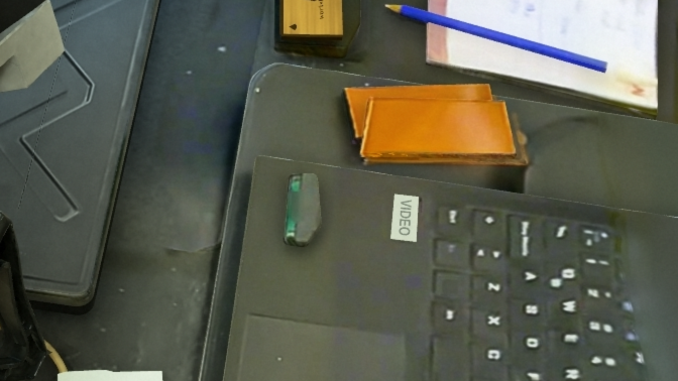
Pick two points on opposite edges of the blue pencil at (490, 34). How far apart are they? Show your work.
True size ≈ 13.9 cm
Edge pixels: (383, 5), (607, 67)
Size in the image = √((607 − 383)² + (67 − 5)²) = 232 px
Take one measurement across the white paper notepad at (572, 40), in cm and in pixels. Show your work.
True size ≈ 13.4 cm
Edge pixels: (442, 15), (657, 57)
Size in the image = √((657 − 442)² + (57 − 15)²) = 219 px
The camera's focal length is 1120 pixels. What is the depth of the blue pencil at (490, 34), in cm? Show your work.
Depth = focal length × true size / size in the image = 1120 × 13.9 / 232 = 67.1 cm
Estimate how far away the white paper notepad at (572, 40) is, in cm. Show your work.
Depth = focal length × true size / size in the image = 1120 × 13.4 / 219 = 68.5 cm
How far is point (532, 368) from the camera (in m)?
0.530
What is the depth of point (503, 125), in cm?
60.6
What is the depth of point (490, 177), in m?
0.597
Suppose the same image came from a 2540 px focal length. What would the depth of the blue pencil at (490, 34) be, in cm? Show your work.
Depth = focal length × true size / size in the image = 2540 × 13.9 / 232 = 152.2 cm
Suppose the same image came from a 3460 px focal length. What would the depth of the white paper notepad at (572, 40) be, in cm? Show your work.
Depth = focal length × true size / size in the image = 3460 × 13.4 / 219 = 211.7 cm
